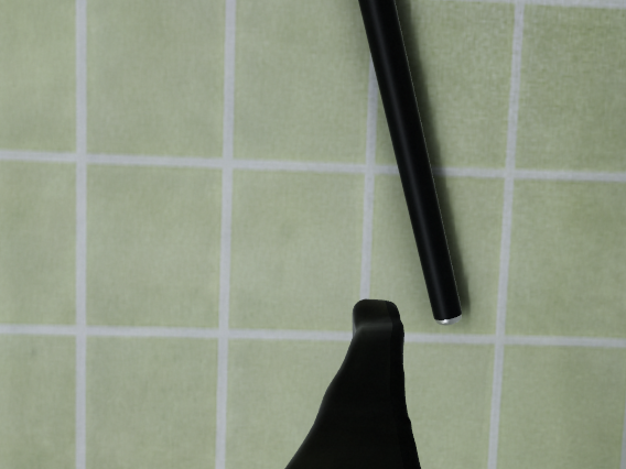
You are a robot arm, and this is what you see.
Estimate the distance between the camera and the black pen located at (407,145). Use millimetres.
Answer:
194
Distance between the spot at (17,75) and the black pen located at (407,145) please
Use millimetres.
Answer:
105
How far is the spot at (190,214) from the spot at (278,271)? Use millimetres.
Answer:
29
How far is the spot at (155,213) to the spot at (44,129)? Use millimetres.
Answer:
37
I need the actual distance from the spot at (273,247) to the spot at (459,243), not the on-screen one. Use millimetres.
Answer:
52
